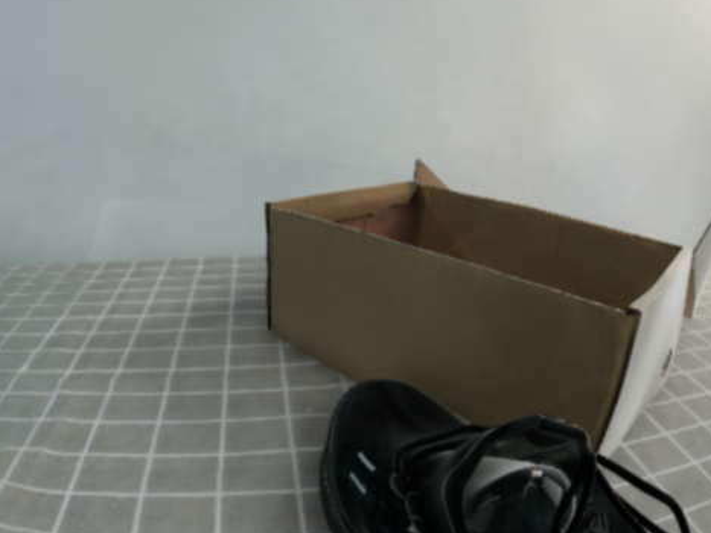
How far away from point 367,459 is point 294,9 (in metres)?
0.606

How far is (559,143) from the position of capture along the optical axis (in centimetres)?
77.9

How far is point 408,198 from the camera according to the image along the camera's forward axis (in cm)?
58.0

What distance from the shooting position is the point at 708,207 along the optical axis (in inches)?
34.66

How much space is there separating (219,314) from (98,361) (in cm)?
14.5

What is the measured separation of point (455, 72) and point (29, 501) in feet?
2.375

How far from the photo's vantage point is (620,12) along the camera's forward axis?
724 millimetres

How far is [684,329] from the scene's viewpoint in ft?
1.730

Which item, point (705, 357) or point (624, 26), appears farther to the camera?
point (624, 26)

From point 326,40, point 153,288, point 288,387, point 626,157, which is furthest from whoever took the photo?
point 626,157

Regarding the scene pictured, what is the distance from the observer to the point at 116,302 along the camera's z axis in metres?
0.539

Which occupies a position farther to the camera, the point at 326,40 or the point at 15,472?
the point at 326,40

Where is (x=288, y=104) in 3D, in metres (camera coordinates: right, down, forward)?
(-0.090, -0.226, 0.688)

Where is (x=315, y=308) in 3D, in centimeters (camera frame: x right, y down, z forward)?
(-3.3, 3.5, 42.5)

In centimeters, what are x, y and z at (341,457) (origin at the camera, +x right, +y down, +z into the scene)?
(-0.6, 10.5, 26.9)

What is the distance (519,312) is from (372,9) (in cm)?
54.4

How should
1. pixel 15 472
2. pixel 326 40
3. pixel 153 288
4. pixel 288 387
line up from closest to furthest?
pixel 15 472 < pixel 288 387 < pixel 153 288 < pixel 326 40

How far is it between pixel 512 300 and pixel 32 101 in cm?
68.6

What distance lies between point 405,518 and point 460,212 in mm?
399

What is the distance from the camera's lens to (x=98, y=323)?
0.485 m

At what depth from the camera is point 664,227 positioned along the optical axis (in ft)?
2.860

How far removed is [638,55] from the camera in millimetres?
754

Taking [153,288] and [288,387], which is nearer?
[288,387]
